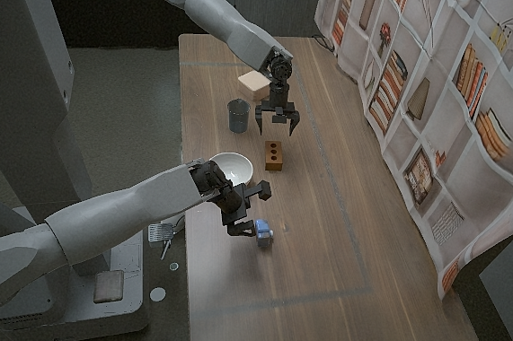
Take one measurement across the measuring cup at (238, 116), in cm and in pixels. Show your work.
Physical size ≈ 12.1 cm
Edges: (238, 97), (238, 133)
Size in the image = 133 - 97 = 36 px
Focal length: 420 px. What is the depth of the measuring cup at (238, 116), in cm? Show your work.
Distance = focal length * physical size / size in the image = 420 * 12.1 / 36 = 141.2 cm
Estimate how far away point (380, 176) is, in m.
1.433
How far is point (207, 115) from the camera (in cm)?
148.7
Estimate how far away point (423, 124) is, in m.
1.236
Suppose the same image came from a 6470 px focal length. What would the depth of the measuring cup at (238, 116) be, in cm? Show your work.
Distance = focal length * physical size / size in the image = 6470 * 12.1 / 36 = 2174.6 cm
